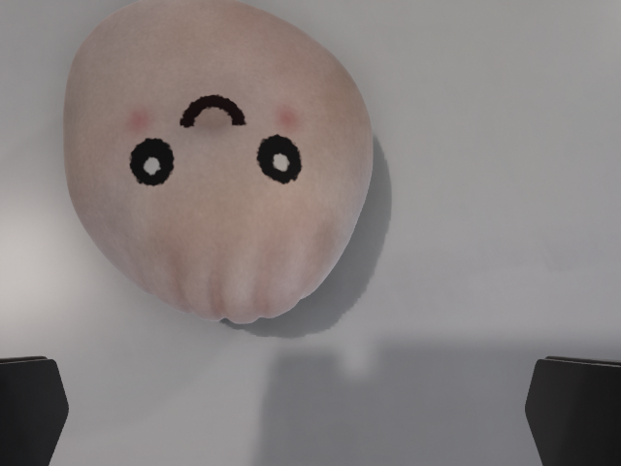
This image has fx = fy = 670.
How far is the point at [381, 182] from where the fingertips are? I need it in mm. 142
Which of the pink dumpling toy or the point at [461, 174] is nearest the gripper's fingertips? pink dumpling toy
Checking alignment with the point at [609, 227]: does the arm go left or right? right
